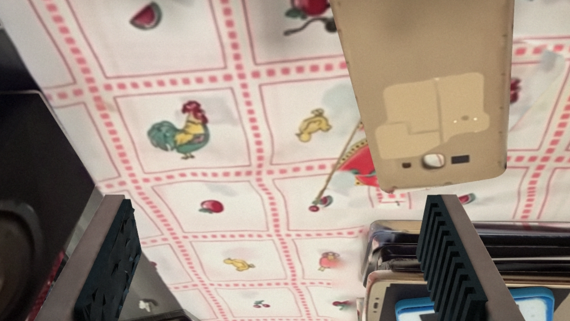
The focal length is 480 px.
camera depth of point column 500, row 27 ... 21.9 centimeters
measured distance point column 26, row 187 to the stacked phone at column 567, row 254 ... 33.3 centimeters
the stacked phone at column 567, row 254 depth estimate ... 31.4 centimeters
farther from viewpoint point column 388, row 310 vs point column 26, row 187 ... Point column 388, row 310
